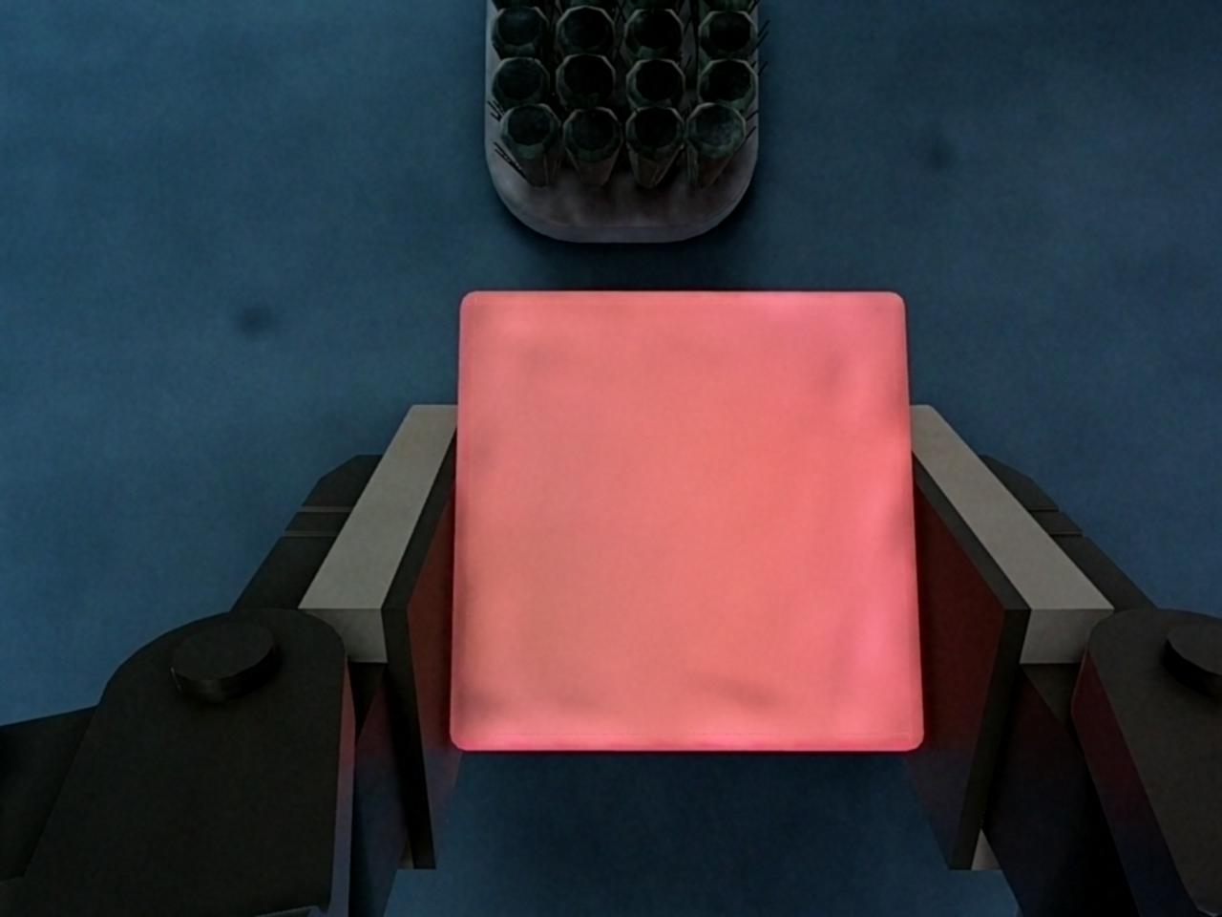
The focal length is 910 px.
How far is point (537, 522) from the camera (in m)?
0.07
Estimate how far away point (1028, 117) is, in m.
0.13
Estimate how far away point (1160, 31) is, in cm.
13.3
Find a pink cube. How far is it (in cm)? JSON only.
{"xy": [746, 438], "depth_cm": 7.1}
